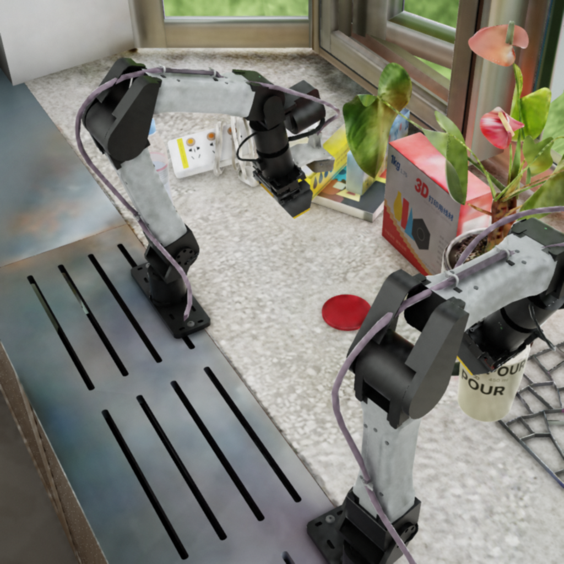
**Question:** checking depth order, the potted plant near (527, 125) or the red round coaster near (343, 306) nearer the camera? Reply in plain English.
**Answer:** For the potted plant near (527, 125) versus the red round coaster near (343, 306), closer to the camera is the potted plant.

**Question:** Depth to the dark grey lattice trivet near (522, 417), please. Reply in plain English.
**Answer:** The distance from the camera to the dark grey lattice trivet near (522, 417) is 1.36 metres.

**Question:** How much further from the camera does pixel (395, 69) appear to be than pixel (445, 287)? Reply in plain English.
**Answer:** Pixel (395, 69) is farther from the camera than pixel (445, 287) by 0.58 metres.

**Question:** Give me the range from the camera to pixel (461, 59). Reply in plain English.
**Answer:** Pixel (461, 59) appears at a camera distance of 1.67 metres.

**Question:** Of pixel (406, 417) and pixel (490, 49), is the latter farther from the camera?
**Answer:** Yes.

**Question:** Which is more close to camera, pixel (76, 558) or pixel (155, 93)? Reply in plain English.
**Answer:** Of pixel (76, 558) and pixel (155, 93), the lower depth value goes to pixel (155, 93).

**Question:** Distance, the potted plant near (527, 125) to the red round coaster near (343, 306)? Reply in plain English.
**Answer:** Straight-line distance, the potted plant near (527, 125) to the red round coaster near (343, 306): 0.44 metres.

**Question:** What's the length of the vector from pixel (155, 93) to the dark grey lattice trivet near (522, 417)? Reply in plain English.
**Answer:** A straight line from pixel (155, 93) to the dark grey lattice trivet near (522, 417) would be 0.73 metres long.

